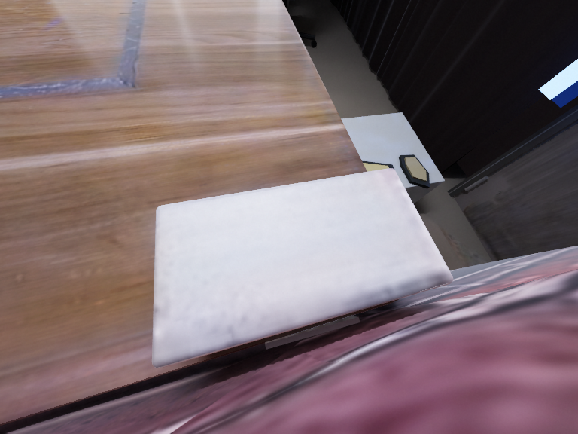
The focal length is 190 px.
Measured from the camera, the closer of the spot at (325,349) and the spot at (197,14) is the spot at (325,349).
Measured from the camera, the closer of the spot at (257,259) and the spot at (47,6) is the spot at (257,259).
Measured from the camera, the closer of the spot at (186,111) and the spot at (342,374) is the spot at (342,374).
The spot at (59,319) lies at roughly 113 millimetres from the camera.
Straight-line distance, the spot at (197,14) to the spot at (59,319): 394 millimetres.
